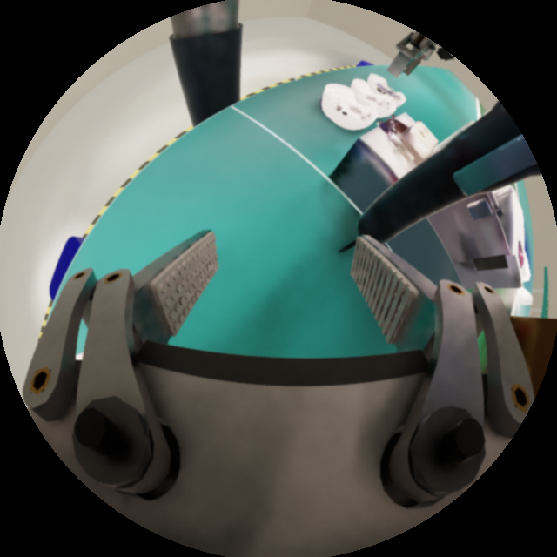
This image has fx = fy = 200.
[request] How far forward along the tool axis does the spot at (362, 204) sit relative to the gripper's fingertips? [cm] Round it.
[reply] Around 11cm forward.
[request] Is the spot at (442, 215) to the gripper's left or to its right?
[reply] Looks like right.
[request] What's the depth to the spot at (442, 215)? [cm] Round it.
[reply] Depth: 12cm.
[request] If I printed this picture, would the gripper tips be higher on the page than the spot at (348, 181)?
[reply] No.
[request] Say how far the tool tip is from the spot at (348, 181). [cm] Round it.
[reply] I'd put it at 13cm.
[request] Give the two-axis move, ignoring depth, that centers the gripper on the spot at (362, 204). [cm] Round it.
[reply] 8cm right and 2cm up, roughly.
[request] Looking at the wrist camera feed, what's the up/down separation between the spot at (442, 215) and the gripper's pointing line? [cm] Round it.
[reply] Moving 3cm up aligns it.
